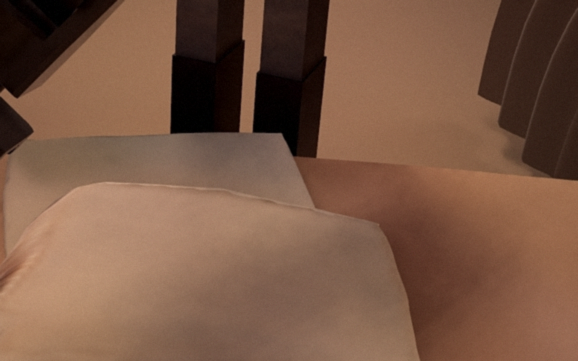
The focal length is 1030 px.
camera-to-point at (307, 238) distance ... 0.73 meters
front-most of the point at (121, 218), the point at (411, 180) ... The point at (121, 218)
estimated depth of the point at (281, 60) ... 1.03 meters
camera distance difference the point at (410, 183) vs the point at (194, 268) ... 0.22 meters
